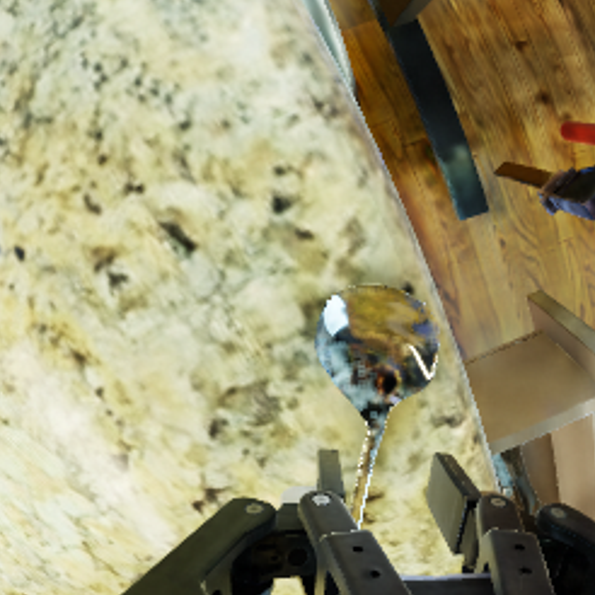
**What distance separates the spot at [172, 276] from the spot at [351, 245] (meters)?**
0.063 m

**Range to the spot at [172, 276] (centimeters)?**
16.4 cm

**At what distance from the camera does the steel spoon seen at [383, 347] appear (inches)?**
6.7 in

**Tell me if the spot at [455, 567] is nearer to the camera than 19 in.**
Yes

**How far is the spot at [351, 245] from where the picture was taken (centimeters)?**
16.0 cm

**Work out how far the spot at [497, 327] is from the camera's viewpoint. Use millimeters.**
1140 mm

